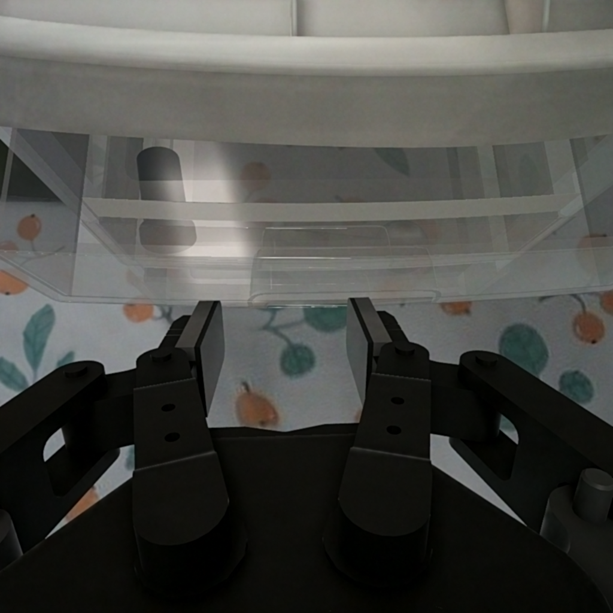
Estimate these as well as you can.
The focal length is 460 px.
Quick one: depth of point (471, 537)?
A) 0.106 metres B) 0.024 metres C) 0.039 metres D) 0.065 metres
Answer:
D)
What depth would a depth sensor at the camera report for point (233, 342)?
A) 0.301 metres B) 0.447 metres C) 0.203 metres D) 0.665 metres
Answer:
A)
what is distance of point (481, 28) to the camera
A) 0.068 metres B) 0.241 metres C) 0.128 metres
Answer:
C)
how far is point (481, 28) from point (600, 466) in real life
A) 0.234 metres B) 0.471 metres C) 0.116 metres D) 0.058 metres
Answer:
C)
Does point (600, 466) appear closer to the camera than point (451, 354) in this picture?
A) Yes B) No
Answer:
A)
